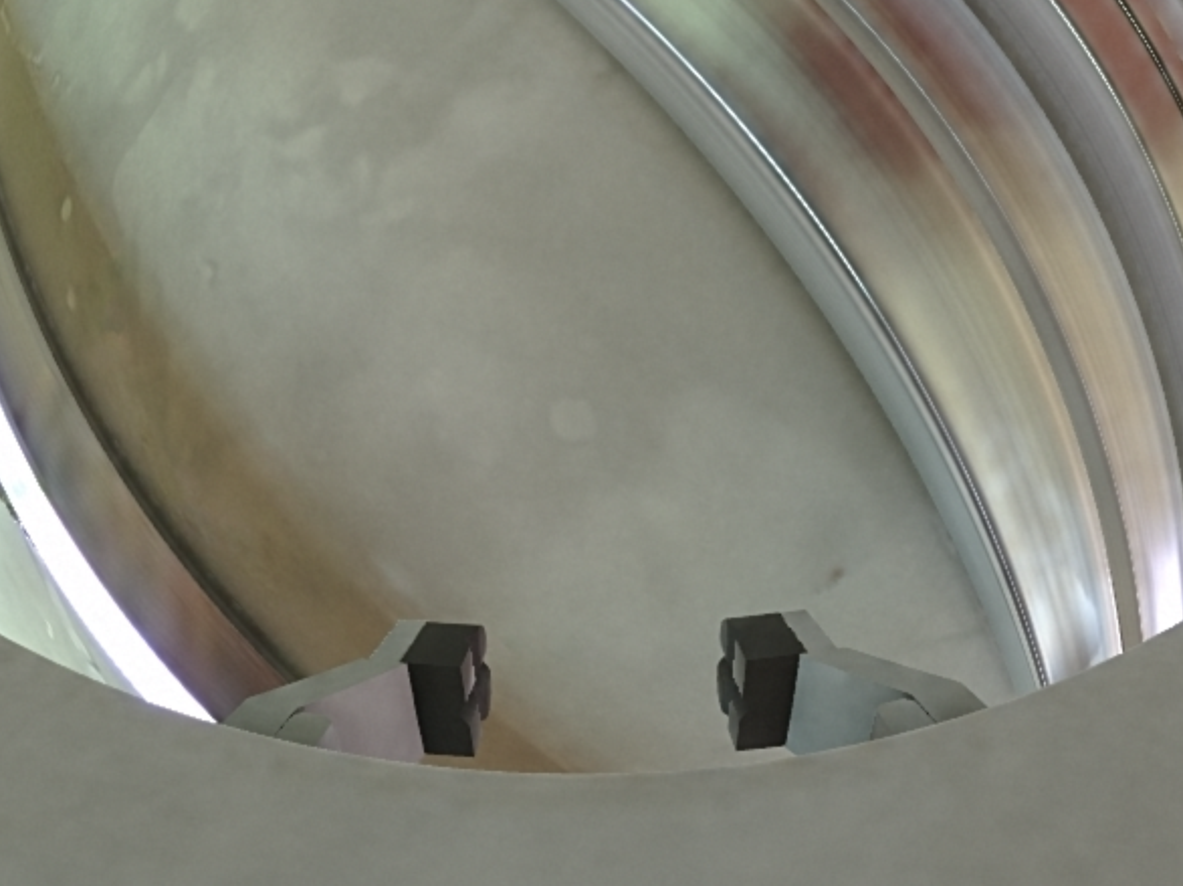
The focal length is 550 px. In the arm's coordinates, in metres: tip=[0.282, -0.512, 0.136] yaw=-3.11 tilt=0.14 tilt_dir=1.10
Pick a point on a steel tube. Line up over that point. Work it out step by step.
Steel tube: at (972, 354)
Going straight down, the gripper lands at: (621, 460)
Gap right in the picture ≈ 0.107 m
Gap up in the picture ≈ 0.047 m
Picture right, in the arm's axes = (cos(yaw), sin(yaw)) = (cos(-3.11), sin(-3.11)) = (-1.000, -0.032)
Picture up, in the arm's axes = (-sin(yaw), cos(yaw)) = (0.032, -1.000)
Move = gap right * picture right + gap up * picture up = 0.107 * (-1.000, -0.032) + 0.047 * (0.032, -1.000) = (-0.105, -0.050) m
Target = tip + move = (0.282, -0.512) + (-0.105, -0.050) = (0.177, -0.562) m
Length of the move = sqrt((-0.105)^2 + (-0.050)^2) = 0.116 m
Lined up before the move (within 0.02 m)? 0.116 >= 0.02, so no
